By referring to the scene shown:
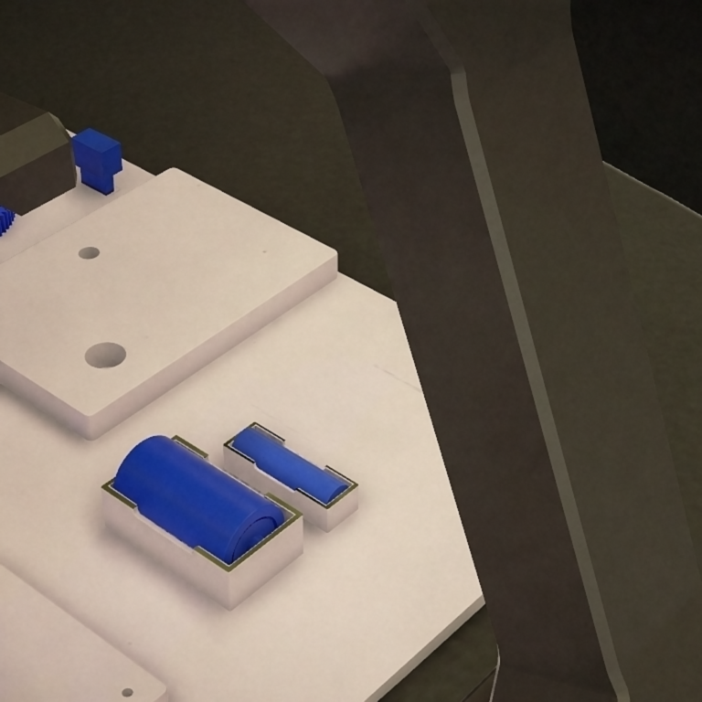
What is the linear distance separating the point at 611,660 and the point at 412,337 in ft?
0.274

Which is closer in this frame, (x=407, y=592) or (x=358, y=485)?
(x=407, y=592)

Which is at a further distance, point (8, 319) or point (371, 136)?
point (8, 319)

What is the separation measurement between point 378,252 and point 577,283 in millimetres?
449

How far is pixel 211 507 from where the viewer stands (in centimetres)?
60.8

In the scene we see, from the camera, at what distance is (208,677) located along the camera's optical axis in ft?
1.926

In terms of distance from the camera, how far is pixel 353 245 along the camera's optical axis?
31.59 inches

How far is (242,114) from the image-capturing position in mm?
894

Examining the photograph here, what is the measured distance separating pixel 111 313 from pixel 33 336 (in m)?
0.035

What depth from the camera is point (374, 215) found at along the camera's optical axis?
1.156 feet

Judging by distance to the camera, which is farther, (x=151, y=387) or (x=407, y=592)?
(x=151, y=387)

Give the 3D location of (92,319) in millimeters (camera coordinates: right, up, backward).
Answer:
(-109, 13, -721)

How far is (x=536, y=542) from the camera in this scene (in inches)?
14.53

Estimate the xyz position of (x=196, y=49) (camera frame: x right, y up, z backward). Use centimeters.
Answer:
(-8.5, 16.7, -94.7)

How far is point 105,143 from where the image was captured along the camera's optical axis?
2.649ft

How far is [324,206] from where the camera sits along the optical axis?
82.8 cm

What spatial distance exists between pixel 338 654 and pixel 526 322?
0.923ft
